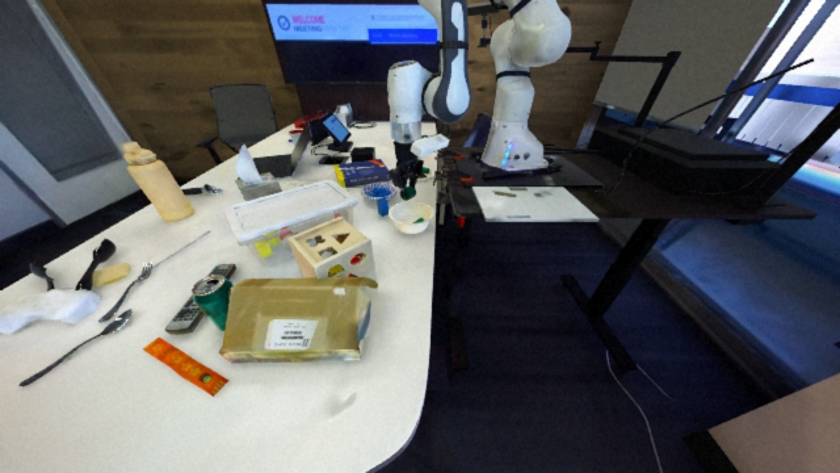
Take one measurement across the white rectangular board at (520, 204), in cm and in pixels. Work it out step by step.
True size ~ 29.6 cm
Edges: (477, 204), (582, 204)
Apparent size = 582 - 477 = 105 px
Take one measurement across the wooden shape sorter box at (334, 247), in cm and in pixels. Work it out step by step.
True size ~ 18.1 cm
Edges: (291, 245), (372, 249)
Apparent size = sqrt((372 - 291)**2 + (249 - 245)**2) = 81 px
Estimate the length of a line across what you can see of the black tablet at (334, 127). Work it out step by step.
True size ~ 24.4 cm
Edges: (328, 113), (343, 150)
Apparent size = sqrt((343 - 328)**2 + (150 - 113)**2) = 40 px
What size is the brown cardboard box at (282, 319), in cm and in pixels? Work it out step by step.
True size ~ 27.2 cm
Edges: (225, 321), (369, 318)
Apparent size = sqrt((369 - 225)**2 + (321 - 318)**2) = 144 px
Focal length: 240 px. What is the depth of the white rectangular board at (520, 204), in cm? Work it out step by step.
Depth = focal length * true size / apparent size = 240 * 29.6 / 105 = 67.7 cm
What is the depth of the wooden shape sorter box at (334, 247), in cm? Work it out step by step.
Depth = focal length * true size / apparent size = 240 * 18.1 / 81 = 53.6 cm
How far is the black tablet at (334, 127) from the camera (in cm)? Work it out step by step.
Depth = focal length * true size / apparent size = 240 * 24.4 / 40 = 146.4 cm
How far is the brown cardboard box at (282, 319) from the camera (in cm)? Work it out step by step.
Depth = focal length * true size / apparent size = 240 * 27.2 / 144 = 45.3 cm
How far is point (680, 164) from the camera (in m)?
0.74
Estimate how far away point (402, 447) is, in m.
0.39
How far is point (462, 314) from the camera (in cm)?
145.5
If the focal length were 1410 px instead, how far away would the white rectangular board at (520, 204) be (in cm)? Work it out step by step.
Depth = focal length * true size / apparent size = 1410 * 29.6 / 105 = 397.5 cm
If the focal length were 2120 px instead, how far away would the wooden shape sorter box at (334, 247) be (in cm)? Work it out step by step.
Depth = focal length * true size / apparent size = 2120 * 18.1 / 81 = 473.7 cm
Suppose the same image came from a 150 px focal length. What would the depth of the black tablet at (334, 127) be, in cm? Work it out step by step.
Depth = focal length * true size / apparent size = 150 * 24.4 / 40 = 91.5 cm
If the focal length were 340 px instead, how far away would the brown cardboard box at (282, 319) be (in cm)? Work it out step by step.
Depth = focal length * true size / apparent size = 340 * 27.2 / 144 = 64.2 cm
